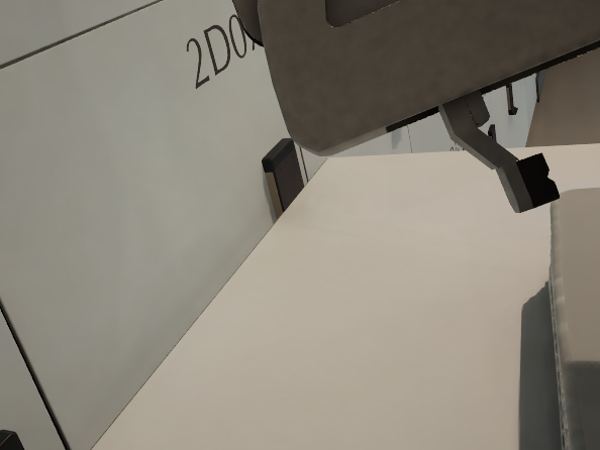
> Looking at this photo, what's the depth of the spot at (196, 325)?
18.8 inches
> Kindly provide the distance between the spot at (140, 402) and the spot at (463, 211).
11.5 inches
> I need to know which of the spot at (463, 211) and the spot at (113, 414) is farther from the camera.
the spot at (463, 211)
